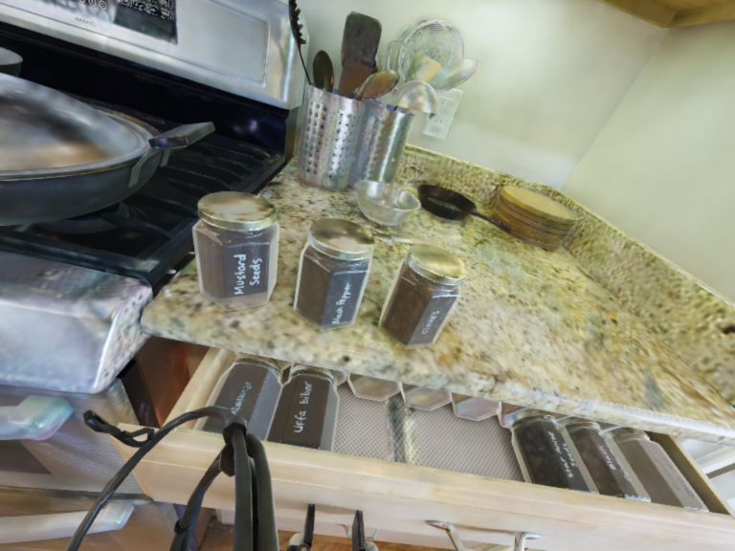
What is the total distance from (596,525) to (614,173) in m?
0.729

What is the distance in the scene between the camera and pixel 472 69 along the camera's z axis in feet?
1.758

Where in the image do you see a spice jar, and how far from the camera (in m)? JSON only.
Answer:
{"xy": [546, 453], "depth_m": 0.357}

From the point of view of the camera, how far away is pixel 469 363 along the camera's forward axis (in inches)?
12.80

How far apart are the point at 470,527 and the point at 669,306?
50.3 cm

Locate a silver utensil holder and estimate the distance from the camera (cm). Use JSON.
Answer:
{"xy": [328, 158], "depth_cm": 58.1}

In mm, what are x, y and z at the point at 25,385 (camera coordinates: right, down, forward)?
(-272, 87, 225)

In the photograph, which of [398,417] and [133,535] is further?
[133,535]

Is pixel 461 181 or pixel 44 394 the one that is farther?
pixel 461 181

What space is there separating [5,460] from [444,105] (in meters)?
0.976

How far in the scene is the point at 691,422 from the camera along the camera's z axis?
1.150 ft

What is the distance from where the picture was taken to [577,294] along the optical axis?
54.6 cm

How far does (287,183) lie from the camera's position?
1.958 feet

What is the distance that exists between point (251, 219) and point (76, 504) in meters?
0.531

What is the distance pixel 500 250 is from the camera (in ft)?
2.025

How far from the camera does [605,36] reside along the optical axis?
0.640 m

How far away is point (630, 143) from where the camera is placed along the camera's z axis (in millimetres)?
657

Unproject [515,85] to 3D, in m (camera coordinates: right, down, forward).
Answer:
(0.365, -0.469, 0.698)

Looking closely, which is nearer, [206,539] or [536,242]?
[536,242]
